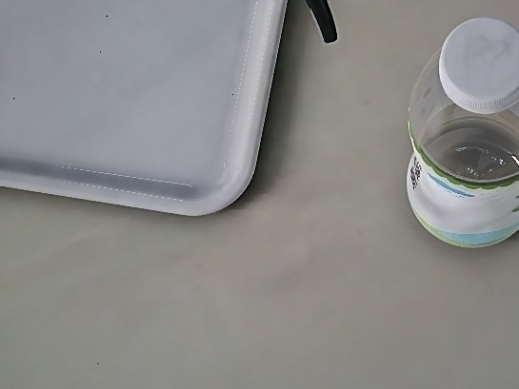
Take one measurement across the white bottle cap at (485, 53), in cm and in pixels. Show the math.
True size ≈ 4.1 cm
Endpoints: (485, 17), (485, 111)
Size in pixels = 111 − 17 = 94 px
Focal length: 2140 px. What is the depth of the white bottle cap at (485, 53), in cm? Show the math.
Distance = focal length × true size ÷ size in pixels = 2140 × 4.1 ÷ 94 = 93.3 cm
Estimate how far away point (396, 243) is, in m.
1.14
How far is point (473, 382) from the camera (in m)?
1.12
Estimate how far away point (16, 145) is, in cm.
115.6
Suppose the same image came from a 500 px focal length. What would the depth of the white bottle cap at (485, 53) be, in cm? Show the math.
Distance = focal length × true size ÷ size in pixels = 500 × 4.1 ÷ 94 = 21.8 cm
